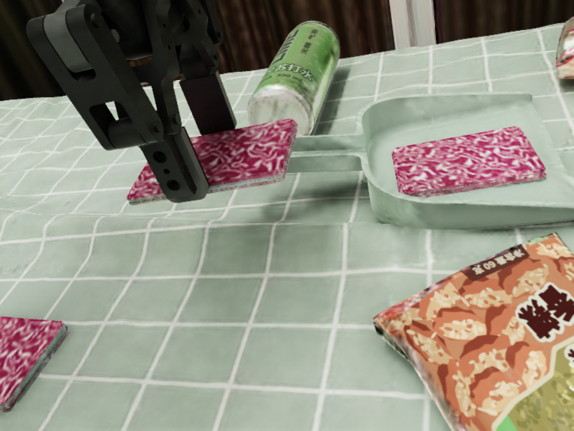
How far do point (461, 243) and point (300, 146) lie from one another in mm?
127

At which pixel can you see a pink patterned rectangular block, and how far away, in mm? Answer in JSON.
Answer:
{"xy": [419, 178], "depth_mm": 348}

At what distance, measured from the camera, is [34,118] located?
63.6cm

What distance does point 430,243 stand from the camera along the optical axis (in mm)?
302

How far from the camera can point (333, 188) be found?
374 millimetres

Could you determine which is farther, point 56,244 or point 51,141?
point 51,141

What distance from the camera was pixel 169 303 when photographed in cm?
32.3

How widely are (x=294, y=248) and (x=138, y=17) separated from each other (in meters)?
0.160

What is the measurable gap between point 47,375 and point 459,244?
9.56 inches

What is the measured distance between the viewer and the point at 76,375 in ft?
0.967

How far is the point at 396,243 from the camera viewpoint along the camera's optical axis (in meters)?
0.305

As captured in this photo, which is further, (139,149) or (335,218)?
(139,149)

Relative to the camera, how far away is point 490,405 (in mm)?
183

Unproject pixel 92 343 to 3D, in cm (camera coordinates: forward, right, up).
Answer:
(31.2, -11.4, -7.5)

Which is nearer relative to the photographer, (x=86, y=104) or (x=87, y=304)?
(x=86, y=104)

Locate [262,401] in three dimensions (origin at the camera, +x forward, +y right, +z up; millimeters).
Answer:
(253, -12, -88)

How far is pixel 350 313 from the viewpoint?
282 millimetres

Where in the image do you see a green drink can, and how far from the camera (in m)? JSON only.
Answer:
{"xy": [303, 59], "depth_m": 0.442}

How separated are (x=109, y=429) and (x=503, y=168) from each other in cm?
27.1
